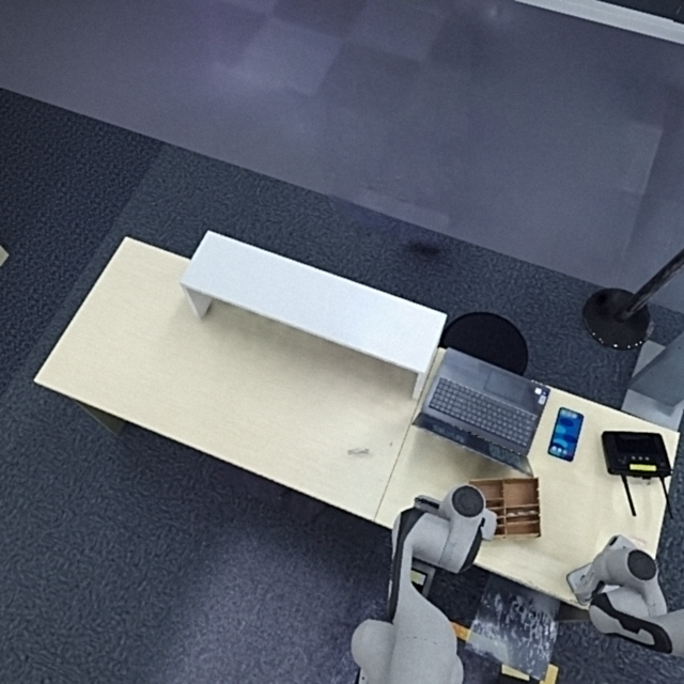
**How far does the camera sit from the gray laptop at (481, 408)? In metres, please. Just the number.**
2.03

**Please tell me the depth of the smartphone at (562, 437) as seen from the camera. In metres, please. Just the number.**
1.99

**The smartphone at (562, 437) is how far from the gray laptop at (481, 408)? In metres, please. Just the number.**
0.26

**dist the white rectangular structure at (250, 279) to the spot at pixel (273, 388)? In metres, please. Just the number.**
0.37

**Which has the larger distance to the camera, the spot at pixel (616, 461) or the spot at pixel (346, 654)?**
spot at pixel (346, 654)

